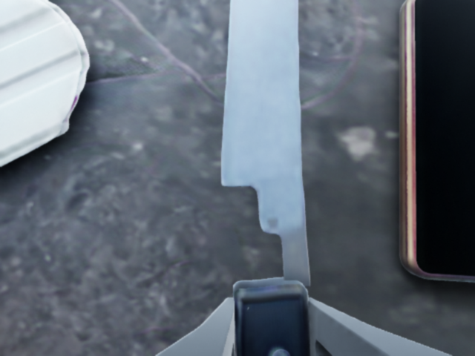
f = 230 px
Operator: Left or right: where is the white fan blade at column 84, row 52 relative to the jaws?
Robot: Left.
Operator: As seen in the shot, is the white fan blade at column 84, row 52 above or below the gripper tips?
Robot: Above.
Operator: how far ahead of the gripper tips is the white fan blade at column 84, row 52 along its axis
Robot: About 0.068 m.
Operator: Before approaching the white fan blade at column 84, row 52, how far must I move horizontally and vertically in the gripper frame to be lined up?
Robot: 0.108 m left; 0.126 m up.
